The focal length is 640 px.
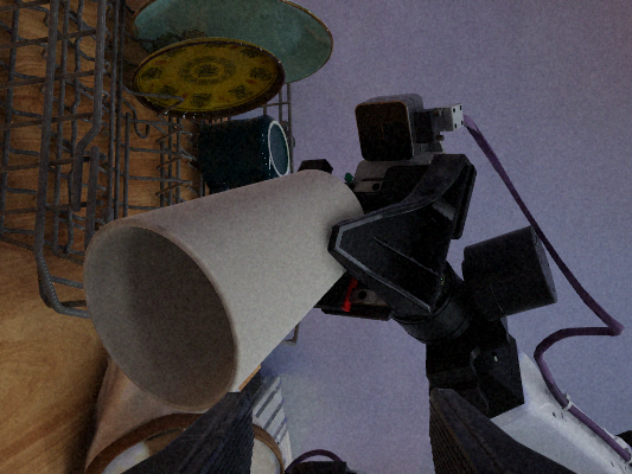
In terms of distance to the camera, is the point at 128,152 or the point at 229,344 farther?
the point at 128,152

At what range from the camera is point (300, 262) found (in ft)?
0.94

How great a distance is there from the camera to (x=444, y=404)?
0.428 feet

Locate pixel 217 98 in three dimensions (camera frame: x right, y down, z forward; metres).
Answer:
(-0.106, -0.149, 0.701)

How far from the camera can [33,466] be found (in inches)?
18.21

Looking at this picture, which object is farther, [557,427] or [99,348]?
[99,348]

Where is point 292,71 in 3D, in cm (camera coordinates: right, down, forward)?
(-2.7, -18.5, 72.3)

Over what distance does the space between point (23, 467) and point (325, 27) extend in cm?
44.7

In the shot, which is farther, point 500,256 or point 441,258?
point 500,256

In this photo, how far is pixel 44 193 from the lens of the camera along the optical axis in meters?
0.40

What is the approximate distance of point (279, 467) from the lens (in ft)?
1.80

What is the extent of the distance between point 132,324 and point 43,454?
234mm

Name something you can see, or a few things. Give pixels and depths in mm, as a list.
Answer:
- grey dish rack [52, 15]: 426 mm
- beige cup [153, 302]: 314 mm
- yellow brown patterned dish [214, 82]: 671 mm

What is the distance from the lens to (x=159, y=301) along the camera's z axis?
1.038 ft

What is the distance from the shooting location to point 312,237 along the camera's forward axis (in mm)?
299

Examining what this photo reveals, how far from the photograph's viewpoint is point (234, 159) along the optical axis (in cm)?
74.4

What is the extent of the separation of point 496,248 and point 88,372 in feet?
1.12

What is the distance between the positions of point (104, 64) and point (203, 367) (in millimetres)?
399
